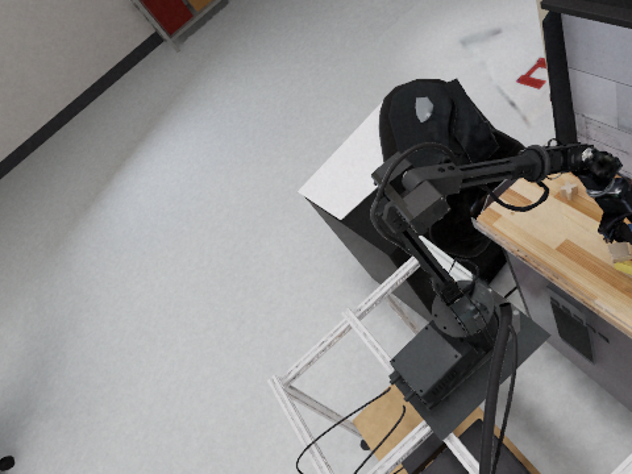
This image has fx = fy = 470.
**Question:** How far are the point at (244,414) and the dark rectangular panel at pixel (573,317) from each other? Report lengths in m.
**Answer:** 1.16

**Question:** Let me know the depth of the dark rectangular panel at pixel (573,317). Report lengths in m.
**Answer:** 0.91

**Question:** how far apart the point at (323,184) and the point at (368,423)
Report lengths in m.
**Answer:** 0.66

**Question:** How far do you reckon the point at (298,302) is from the point at (365,289)? Report lengths in m.
**Answer:** 0.28

